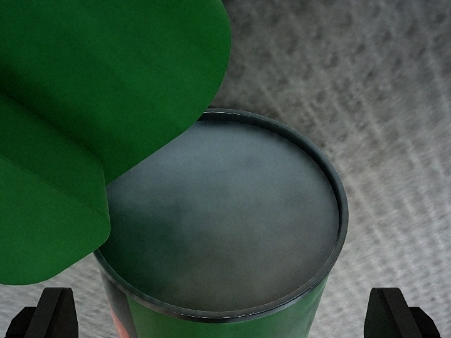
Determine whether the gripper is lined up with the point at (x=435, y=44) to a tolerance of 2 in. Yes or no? no
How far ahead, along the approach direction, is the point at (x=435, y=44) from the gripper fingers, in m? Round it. ~0.04 m
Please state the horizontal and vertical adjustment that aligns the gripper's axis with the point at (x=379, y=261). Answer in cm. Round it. right by 8 cm, down by 5 cm
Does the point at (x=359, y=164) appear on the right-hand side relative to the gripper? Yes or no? yes
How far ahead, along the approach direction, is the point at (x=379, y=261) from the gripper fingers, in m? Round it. ~0.08 m
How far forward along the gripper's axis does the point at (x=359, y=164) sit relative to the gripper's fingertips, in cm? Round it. ~5 cm
